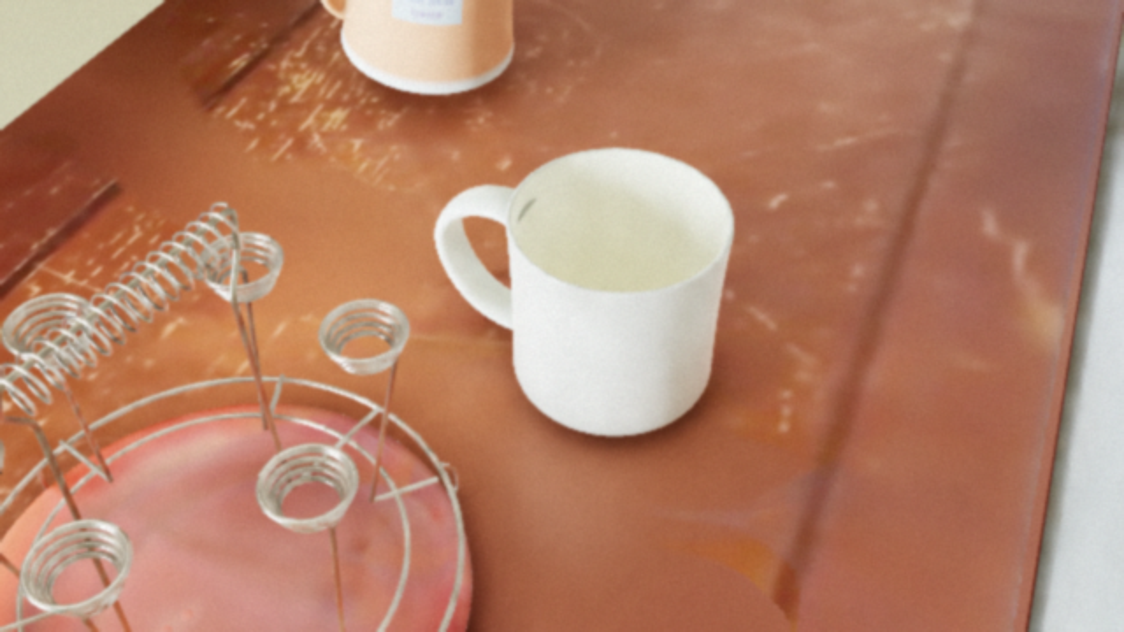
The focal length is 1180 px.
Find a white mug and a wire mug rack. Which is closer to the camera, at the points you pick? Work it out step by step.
White mug: pixel (589, 330), depth ≈ 45.5 cm
Wire mug rack: pixel (345, 499), depth ≈ 33.7 cm
Comparison: 33.7 < 45.5
Closer: wire mug rack
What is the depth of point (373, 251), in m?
0.591
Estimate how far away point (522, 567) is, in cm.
46.1
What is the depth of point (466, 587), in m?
0.440
